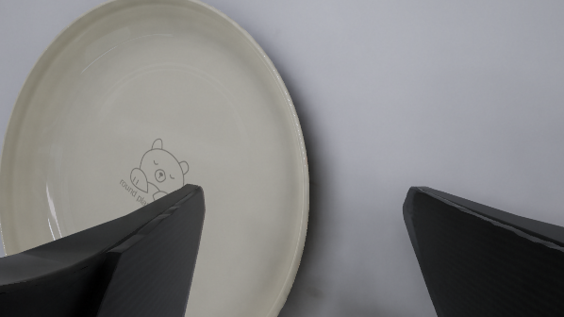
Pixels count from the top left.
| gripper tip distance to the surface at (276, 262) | 91 millimetres. |
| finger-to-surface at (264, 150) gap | 89 millimetres. |
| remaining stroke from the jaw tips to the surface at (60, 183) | 89 millimetres. |
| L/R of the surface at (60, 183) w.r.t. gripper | Left. |
